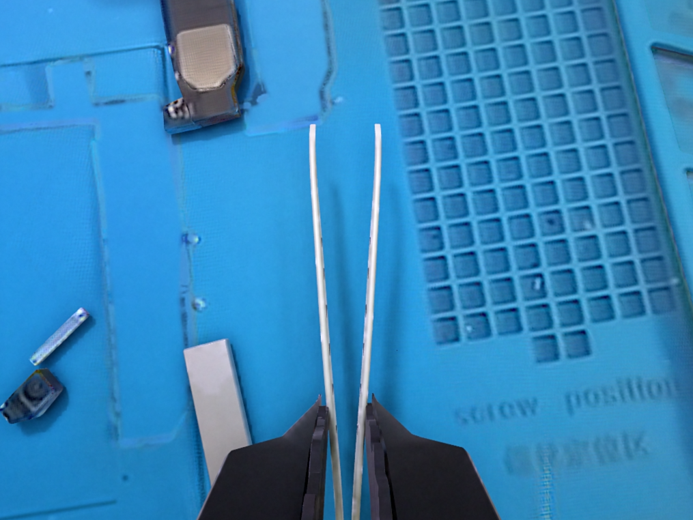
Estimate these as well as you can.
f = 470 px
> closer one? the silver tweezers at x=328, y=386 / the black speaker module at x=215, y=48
the silver tweezers
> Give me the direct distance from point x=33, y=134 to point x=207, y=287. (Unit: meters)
around 0.065 meters
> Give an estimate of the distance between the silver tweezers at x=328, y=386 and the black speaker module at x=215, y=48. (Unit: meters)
around 0.093 meters
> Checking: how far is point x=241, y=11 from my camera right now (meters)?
around 0.133 meters
